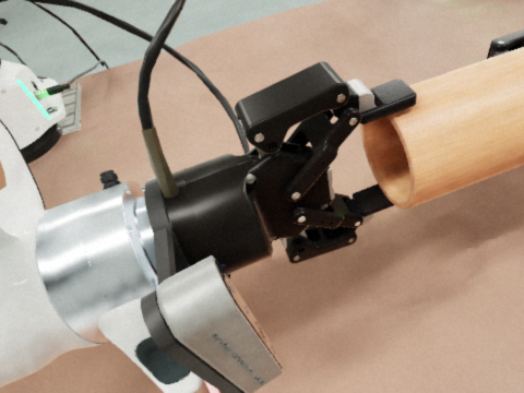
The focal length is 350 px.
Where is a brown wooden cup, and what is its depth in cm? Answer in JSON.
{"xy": [401, 149], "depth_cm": 28.8}
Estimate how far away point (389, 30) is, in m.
0.739
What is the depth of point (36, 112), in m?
0.608
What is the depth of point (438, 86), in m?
0.227
